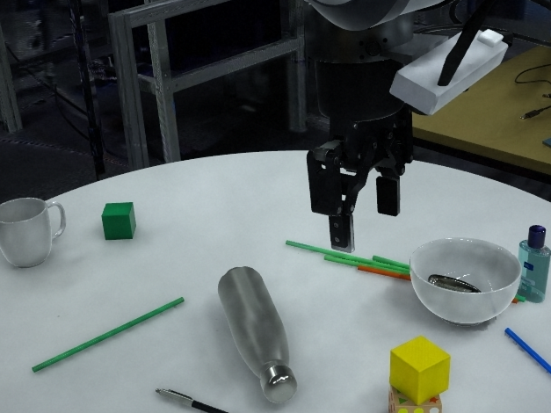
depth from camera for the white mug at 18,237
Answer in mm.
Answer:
1278mm
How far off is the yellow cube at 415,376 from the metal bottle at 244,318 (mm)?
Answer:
259mm
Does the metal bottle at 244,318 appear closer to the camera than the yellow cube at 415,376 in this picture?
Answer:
no
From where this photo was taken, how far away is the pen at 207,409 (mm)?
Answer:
987mm
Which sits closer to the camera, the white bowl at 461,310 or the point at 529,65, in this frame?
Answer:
the white bowl at 461,310
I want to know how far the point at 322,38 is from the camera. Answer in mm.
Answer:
629mm
